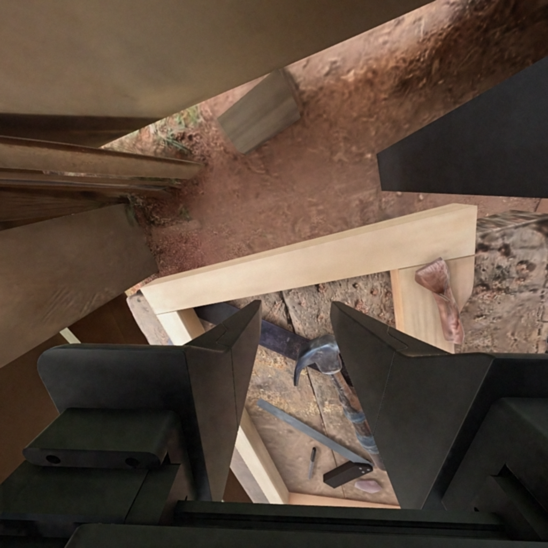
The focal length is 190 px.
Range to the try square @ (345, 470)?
Close to 15.6 inches.
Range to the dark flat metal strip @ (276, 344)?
Close to 12.1 inches.
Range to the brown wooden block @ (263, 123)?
Close to 26.8 inches.
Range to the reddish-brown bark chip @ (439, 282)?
Close to 7.1 inches.
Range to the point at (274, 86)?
Close to 25.0 inches.
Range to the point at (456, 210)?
Close to 6.6 inches.
